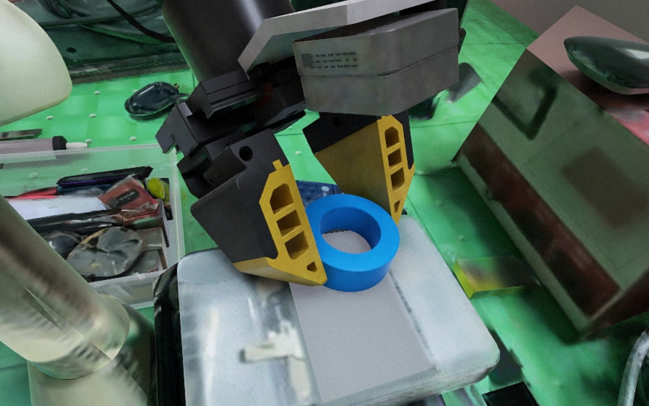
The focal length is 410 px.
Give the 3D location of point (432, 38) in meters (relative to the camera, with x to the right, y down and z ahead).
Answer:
(0.032, -0.048, 0.121)

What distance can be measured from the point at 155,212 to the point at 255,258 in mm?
164

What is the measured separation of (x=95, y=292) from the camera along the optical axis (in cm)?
19.5

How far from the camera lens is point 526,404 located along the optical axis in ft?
0.752

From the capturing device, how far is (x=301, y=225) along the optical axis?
0.573ft

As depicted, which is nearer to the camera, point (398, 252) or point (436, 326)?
point (436, 326)

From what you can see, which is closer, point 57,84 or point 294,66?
point 57,84

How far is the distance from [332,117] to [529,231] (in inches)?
9.04

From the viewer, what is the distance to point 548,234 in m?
0.331

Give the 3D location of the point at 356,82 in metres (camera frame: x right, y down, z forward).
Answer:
(0.010, -0.035, 0.121)

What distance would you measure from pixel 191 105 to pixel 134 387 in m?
0.157

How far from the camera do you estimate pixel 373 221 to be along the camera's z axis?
21.3cm

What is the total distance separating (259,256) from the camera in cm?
16.8

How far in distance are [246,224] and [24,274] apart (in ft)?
0.269

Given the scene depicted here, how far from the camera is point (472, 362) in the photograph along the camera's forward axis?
18.1 cm

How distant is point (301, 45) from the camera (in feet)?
0.425

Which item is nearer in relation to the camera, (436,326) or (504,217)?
(436,326)

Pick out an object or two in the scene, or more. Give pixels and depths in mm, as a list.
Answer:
- small rectangular block (480, 270): 334 mm
- blue tape roll (323, 218): 210 mm
- grey irregular disc (105, 259): 267 mm
